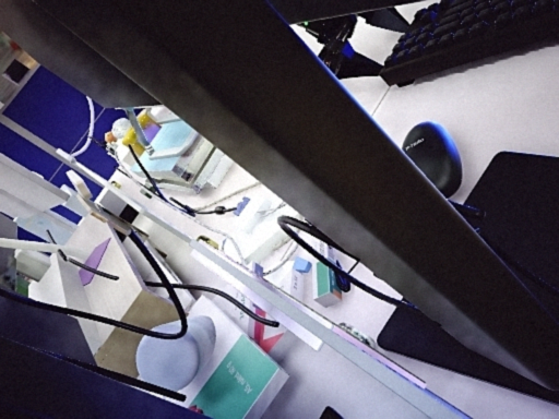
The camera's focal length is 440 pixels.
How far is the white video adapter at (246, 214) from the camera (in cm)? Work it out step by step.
True span ≈ 5.6 cm
Opposite edges: (238, 226), (260, 195)
Apparent span = √((260 − 238)² + (226 − 195)²) = 38 px
Depth = focal length × true span ÷ apparent span = 440 × 5.6 ÷ 38 = 64.8 cm
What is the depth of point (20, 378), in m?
0.159
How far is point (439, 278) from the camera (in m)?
0.194
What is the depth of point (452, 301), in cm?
20.7
